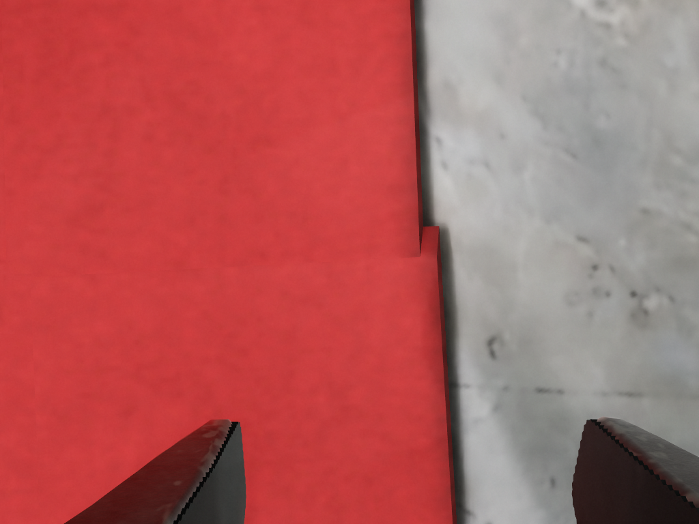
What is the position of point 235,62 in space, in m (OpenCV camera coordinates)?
(-0.022, -0.038, 0.148)

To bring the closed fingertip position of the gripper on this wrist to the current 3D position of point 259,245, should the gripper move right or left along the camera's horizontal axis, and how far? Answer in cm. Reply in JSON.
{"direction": "left", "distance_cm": 2.4}

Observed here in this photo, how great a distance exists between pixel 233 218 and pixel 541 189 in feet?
0.201

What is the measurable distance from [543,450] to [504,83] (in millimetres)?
74

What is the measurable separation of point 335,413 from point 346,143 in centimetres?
5.1

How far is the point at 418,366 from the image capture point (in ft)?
0.492

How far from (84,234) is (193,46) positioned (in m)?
0.041

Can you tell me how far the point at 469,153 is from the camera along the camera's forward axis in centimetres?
15.7

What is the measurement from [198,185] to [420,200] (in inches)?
1.66

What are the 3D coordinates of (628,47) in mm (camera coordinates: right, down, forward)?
(56, -43, 159)

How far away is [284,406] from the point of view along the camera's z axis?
148mm

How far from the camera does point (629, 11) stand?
0.159 meters

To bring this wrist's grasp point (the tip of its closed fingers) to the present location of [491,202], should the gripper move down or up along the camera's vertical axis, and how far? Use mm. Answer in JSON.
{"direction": "up", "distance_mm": 36}

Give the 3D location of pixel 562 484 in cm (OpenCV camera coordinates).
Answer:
(4.3, 4.4, 15.7)

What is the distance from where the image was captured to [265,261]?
0.148 m

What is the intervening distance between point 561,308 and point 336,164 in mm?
53

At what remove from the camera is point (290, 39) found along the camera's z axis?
149 millimetres

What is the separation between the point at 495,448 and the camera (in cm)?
15.6

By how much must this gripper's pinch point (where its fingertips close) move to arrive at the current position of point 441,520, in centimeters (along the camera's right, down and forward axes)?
(1.0, 2.5, 5.4)

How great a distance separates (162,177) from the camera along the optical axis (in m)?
0.147

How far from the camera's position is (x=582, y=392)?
15.8cm

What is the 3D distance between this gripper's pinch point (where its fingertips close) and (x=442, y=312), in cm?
5.9
